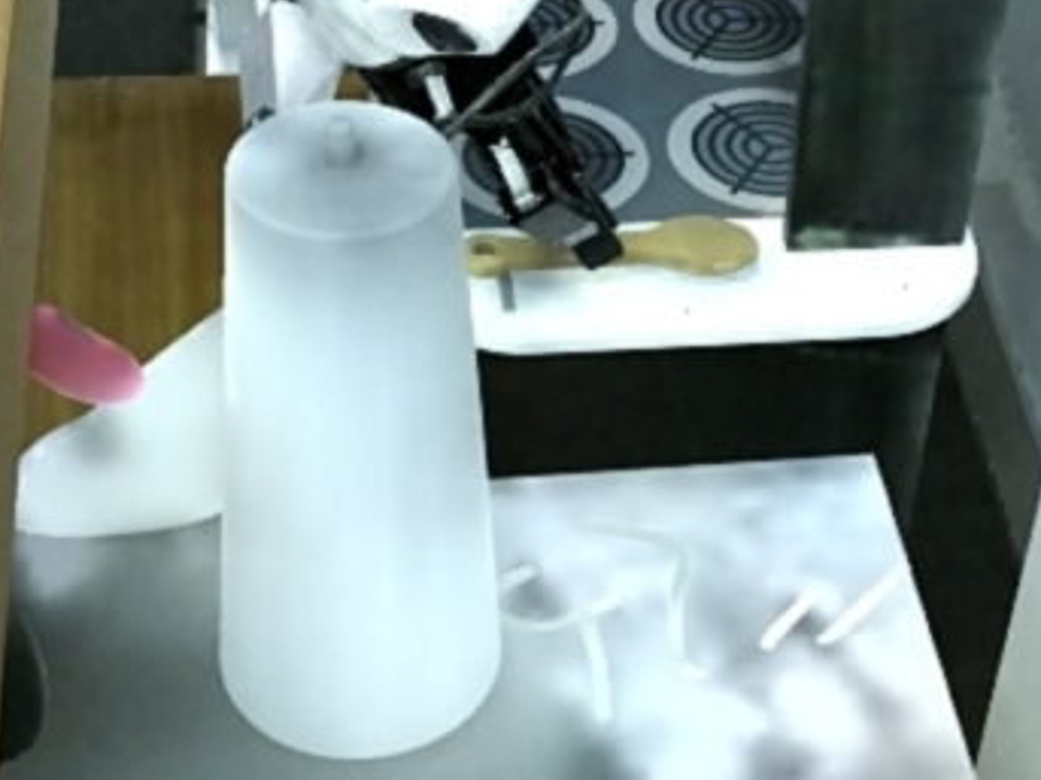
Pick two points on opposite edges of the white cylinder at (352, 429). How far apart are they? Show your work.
Real span ≈ 7.2 cm
Endpoints: (221, 429), (481, 429)
Span in pixels = 481 − 221 = 260 px
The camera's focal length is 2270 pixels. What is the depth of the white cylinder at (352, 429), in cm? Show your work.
Depth = focal length × real span / span in pixels = 2270 × 7.2 / 260 = 62.9 cm
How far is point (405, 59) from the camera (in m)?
1.04
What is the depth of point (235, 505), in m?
0.65
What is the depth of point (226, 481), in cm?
64.8
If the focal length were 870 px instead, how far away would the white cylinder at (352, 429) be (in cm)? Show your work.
Depth = focal length × real span / span in pixels = 870 × 7.2 / 260 = 24.1 cm
